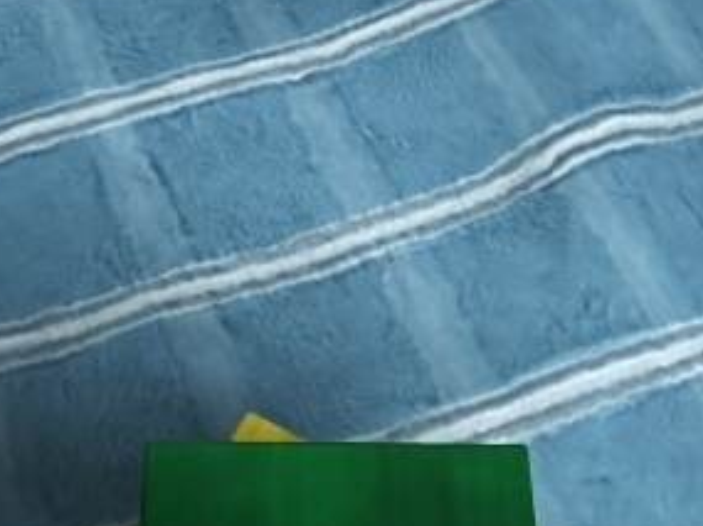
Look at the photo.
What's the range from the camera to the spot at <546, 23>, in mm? 335 mm
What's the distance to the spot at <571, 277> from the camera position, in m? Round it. 0.30 m
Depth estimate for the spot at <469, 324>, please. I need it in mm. 292 mm
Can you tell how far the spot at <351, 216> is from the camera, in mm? 308 mm
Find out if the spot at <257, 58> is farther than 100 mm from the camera yes
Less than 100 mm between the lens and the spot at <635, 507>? no
